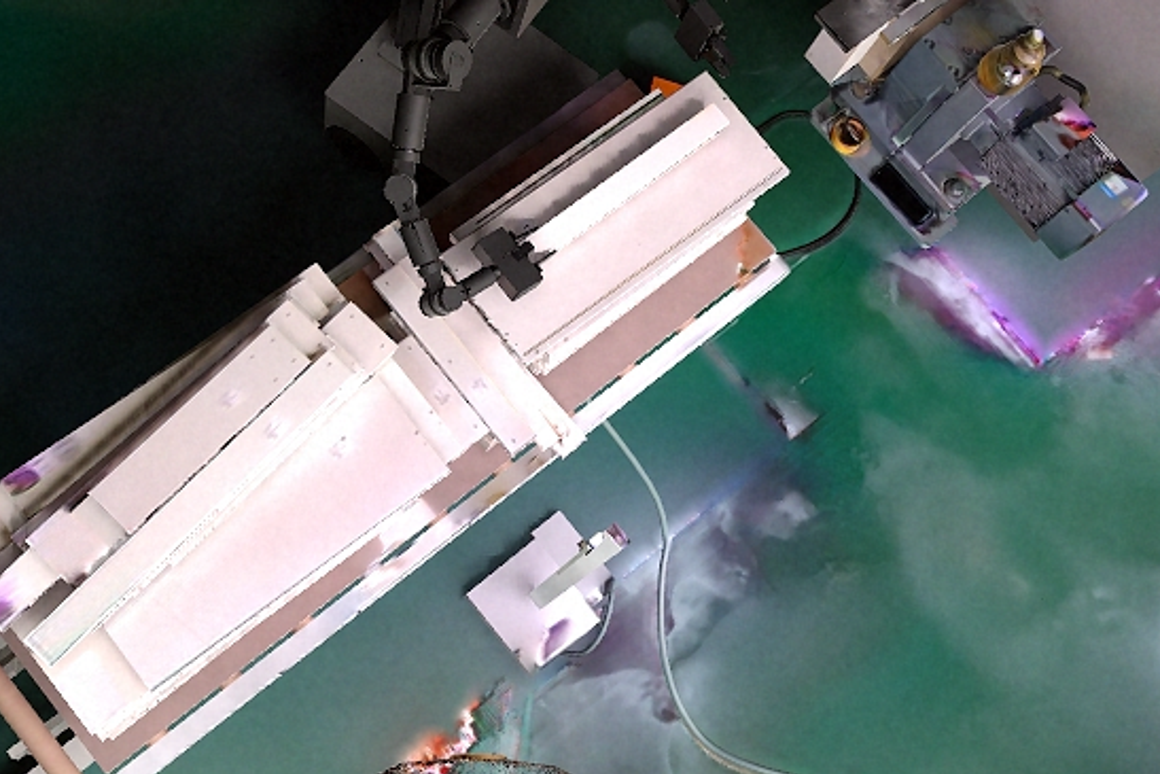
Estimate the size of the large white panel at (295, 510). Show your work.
Physical size: about 78.7 cm
Opposite edges: (116, 645), (413, 423)
Apparent size = sqrt((413 - 116)^2 + (645 - 423)^2) = 371 px
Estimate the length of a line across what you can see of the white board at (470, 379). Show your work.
Physical size: about 53.6 cm
Opposite edges: (384, 272), (524, 447)
Apparent size = sqrt((524 - 384)^2 + (447 - 272)^2) = 224 px
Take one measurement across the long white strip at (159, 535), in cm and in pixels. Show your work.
Physical size: about 87.5 cm
Opposite edges: (36, 655), (341, 360)
Apparent size = sqrt((341 - 36)^2 + (655 - 360)^2) = 424 px
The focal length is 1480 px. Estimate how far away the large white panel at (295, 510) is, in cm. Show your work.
Depth = focal length * physical size / apparent size = 1480 * 78.7 / 371 = 314.0 cm
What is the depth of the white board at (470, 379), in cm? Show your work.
Depth = focal length * physical size / apparent size = 1480 * 53.6 / 224 = 354.1 cm
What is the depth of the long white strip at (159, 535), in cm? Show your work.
Depth = focal length * physical size / apparent size = 1480 * 87.5 / 424 = 305.4 cm
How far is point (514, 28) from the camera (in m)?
3.452
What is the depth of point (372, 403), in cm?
328.7
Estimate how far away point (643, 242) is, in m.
3.556
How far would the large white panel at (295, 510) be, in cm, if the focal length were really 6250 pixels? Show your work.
Depth = focal length * physical size / apparent size = 6250 * 78.7 / 371 = 1325.8 cm
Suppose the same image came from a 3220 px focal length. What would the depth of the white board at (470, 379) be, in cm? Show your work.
Depth = focal length * physical size / apparent size = 3220 * 53.6 / 224 = 770.5 cm
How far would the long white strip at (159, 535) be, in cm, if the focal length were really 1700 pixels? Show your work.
Depth = focal length * physical size / apparent size = 1700 * 87.5 / 424 = 350.8 cm
